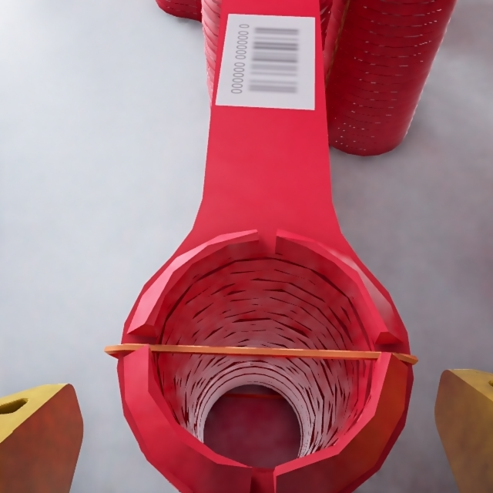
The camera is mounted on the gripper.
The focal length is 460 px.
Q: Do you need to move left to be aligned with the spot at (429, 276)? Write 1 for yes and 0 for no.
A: 0
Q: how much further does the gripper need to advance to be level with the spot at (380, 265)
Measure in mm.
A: about 66 mm
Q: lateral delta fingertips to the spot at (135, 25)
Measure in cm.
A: left 5.3 cm
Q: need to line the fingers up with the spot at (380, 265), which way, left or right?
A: right
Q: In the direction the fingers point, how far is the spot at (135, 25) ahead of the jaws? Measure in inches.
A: about 6.8 in
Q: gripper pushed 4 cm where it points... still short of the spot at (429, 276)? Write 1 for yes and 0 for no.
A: 1
